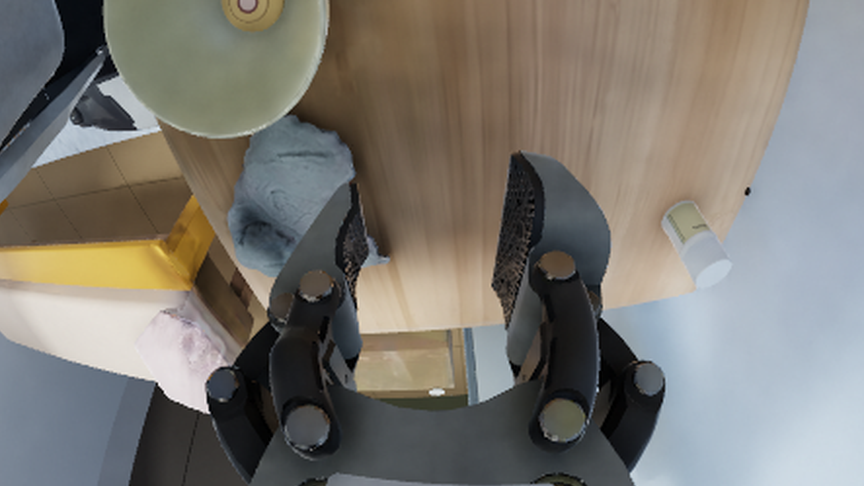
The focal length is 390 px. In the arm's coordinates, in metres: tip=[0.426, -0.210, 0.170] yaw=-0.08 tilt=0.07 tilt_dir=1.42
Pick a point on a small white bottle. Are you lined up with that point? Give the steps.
Small white bottle: pixel (673, 223)
Where the gripper would land: (428, 67)
Error right in the image ≈ 0.203 m
Error up in the image ≈ -0.121 m
Image right, in the arm's axes = (cos(yaw), sin(yaw)) = (cos(-0.08), sin(-0.08)) = (0.997, -0.080)
Image up, in the arm's axes = (-sin(yaw), cos(yaw)) = (0.080, 0.997)
Move = error right × image right + error up × image up = 0.203 × (0.997, -0.080) + (-0.121) × (0.080, 0.997) = (0.193, -0.137) m
New position = tip + move = (0.426, -0.210) + (0.193, -0.137) = (0.619, -0.347) m
Distance to move = √(0.193² + (-0.137)²) = 0.237 m
Lined up (within 0.02 m)? 0.237 ≥ 0.02, so no
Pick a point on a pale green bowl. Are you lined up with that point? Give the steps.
Pale green bowl: pixel (168, 14)
Where the gripper would land: (428, 67)
Error right in the image ≈ -0.138 m
Error up in the image ≈ 0.057 m
Image right, in the arm's axes = (cos(yaw), sin(yaw)) = (cos(-0.08), sin(-0.08)) = (0.997, -0.080)
Image up, in the arm's axes = (-sin(yaw), cos(yaw)) = (0.080, 0.997)
Move = error right × image right + error up × image up = -0.138 × (0.997, -0.080) + 0.057 × (0.080, 0.997) = (-0.133, 0.068) m
New position = tip + move = (0.426, -0.210) + (-0.133, 0.068) = (0.293, -0.142) m
Distance to move = √((-0.133)² + 0.068²) = 0.149 m
Lined up (within 0.02 m)? 0.149 ≥ 0.02, so no
